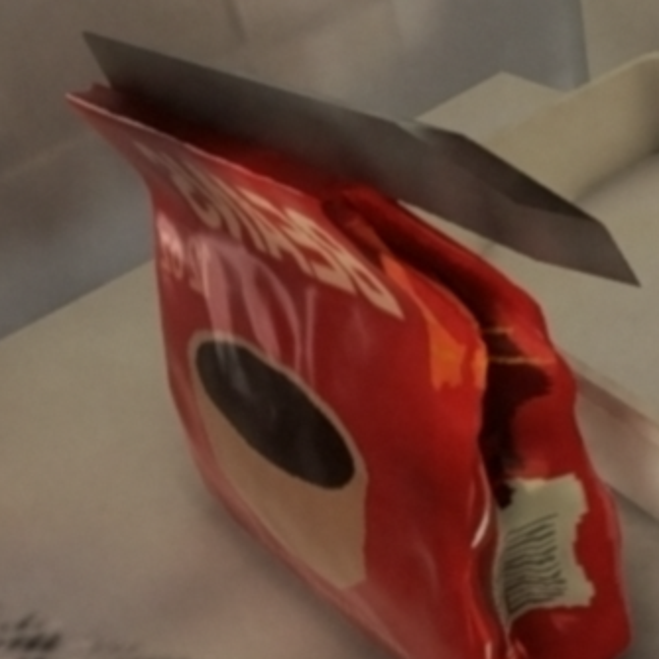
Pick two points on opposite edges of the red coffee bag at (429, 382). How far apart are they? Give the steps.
Real span ≈ 17.1 cm
Endpoints: (93, 80), (621, 555)
Span in the image = √((621 − 93)² + (555 − 80)²) = 710 px
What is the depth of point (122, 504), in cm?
36.8
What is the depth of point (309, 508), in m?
0.283
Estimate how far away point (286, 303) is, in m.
0.267
